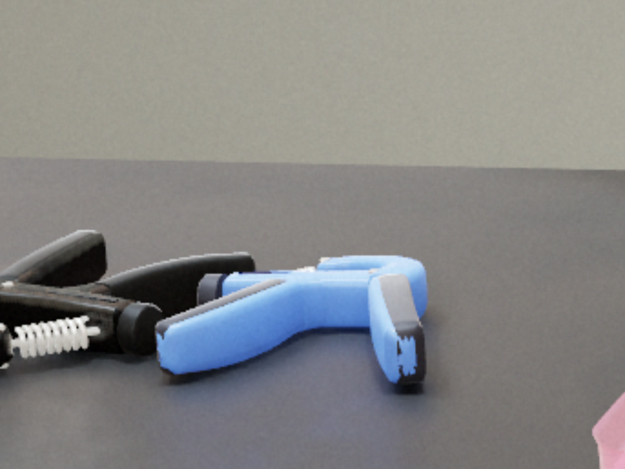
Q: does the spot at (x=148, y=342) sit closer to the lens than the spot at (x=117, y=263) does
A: Yes
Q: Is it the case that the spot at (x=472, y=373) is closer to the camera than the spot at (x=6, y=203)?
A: Yes
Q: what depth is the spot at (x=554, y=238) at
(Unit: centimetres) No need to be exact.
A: 99
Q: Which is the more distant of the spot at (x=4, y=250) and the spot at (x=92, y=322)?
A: spot at (x=4, y=250)
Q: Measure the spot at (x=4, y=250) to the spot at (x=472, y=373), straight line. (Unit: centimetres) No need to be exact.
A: 36
